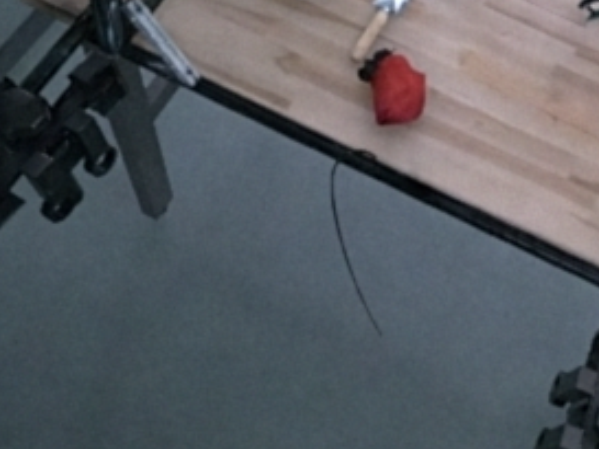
Query: Say which is more distant from the camera: pixel x=356, y=393 or the trowel at pixel x=393, y=3.
Result: pixel x=356, y=393
Query: What depth would a depth sensor at the camera report for pixel x=273, y=25, in centimeters? Leave out the unit.
Result: 114
Query: what depth is pixel x=86, y=281 at
I need it in centimeters. Leave out the unit.
Result: 190
Query: From the camera, how far is pixel x=575, y=174, in centimeters? Leave out the unit.
Result: 106
